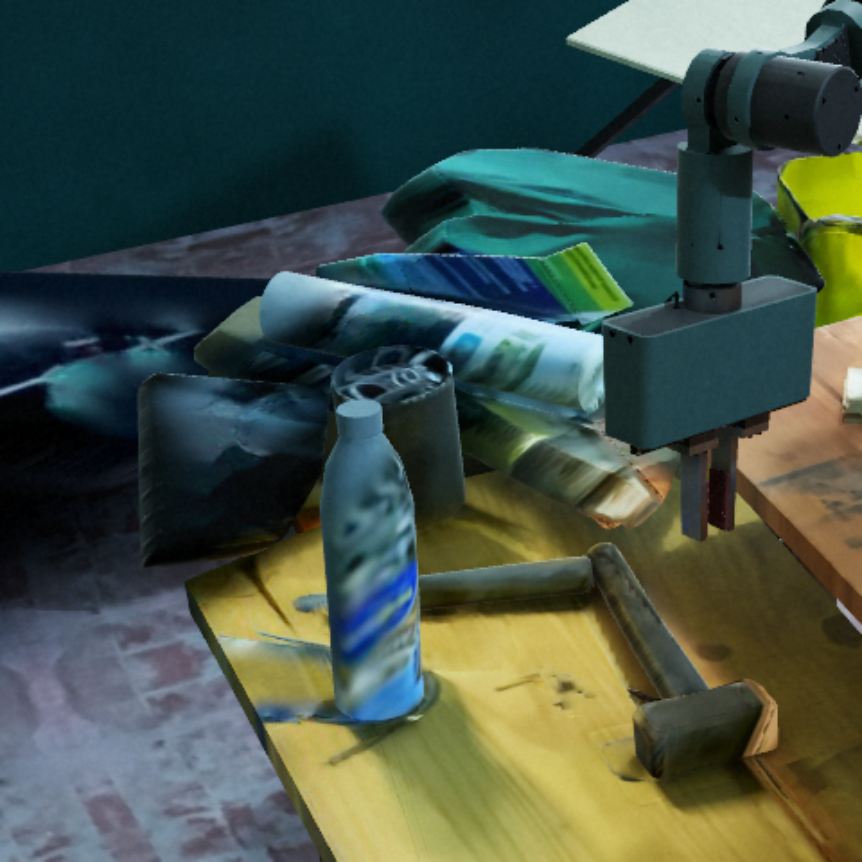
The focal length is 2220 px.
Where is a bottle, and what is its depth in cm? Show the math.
Position in the image: (379, 613)
Endpoints: (359, 400), (381, 723)
Size in the image = sqrt((381 - 359)^2 + (723 - 400)^2) = 324 px
Physical size ≈ 23.5 cm
Distance from the camera = focal length * physical size / size in the image = 2220 * 23.5 / 324 = 161.0 cm
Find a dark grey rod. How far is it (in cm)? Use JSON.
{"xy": [492, 586], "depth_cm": 167.2}
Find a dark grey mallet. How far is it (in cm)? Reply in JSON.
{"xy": [719, 733], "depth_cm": 150.1}
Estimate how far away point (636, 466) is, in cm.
172.0
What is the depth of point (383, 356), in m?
1.799
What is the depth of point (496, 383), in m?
1.801
